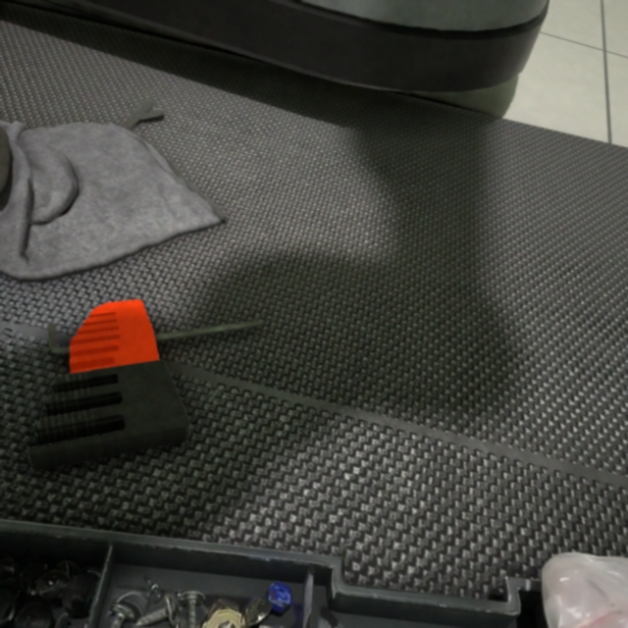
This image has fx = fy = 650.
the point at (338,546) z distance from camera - 10.5in
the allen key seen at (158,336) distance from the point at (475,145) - 13.0in
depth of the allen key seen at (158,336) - 12.6in
